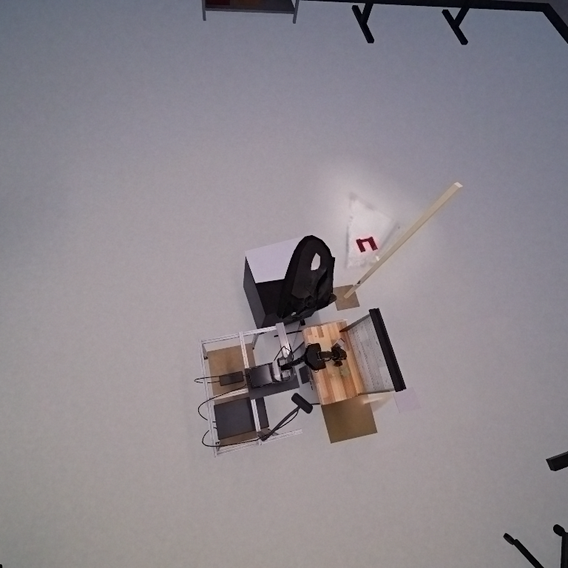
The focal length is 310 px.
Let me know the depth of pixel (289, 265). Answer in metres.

1.85

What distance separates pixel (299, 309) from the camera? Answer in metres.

1.73

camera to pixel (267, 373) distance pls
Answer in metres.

1.49

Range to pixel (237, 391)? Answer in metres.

1.53

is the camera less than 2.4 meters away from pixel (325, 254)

yes

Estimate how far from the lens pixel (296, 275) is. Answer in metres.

1.78

